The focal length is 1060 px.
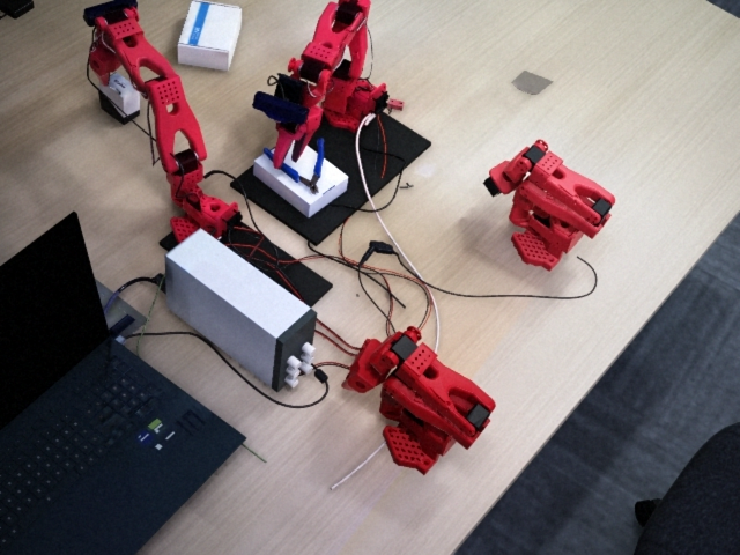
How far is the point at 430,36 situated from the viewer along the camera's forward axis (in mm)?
2069

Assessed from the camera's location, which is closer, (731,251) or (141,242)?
(141,242)

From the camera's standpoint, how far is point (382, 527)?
1429mm

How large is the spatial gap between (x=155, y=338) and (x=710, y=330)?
5.276ft

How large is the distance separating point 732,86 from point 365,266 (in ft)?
2.93

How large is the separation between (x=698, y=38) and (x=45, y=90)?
4.234 feet

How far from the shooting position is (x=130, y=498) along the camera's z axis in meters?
1.39

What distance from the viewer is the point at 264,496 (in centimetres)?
143.7

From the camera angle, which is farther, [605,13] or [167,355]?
[605,13]

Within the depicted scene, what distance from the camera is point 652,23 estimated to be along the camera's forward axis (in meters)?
2.18

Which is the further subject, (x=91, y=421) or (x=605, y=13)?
(x=605, y=13)

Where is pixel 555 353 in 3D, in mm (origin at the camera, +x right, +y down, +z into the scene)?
(288, 117, 1640)

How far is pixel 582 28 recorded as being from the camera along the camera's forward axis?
2.14 meters

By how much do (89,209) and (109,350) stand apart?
295 mm

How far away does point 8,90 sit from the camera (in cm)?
184.6

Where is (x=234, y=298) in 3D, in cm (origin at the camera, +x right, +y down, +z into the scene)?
(-18.8, 3.0, 146.4)

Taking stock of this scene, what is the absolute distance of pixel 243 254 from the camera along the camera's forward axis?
1622mm
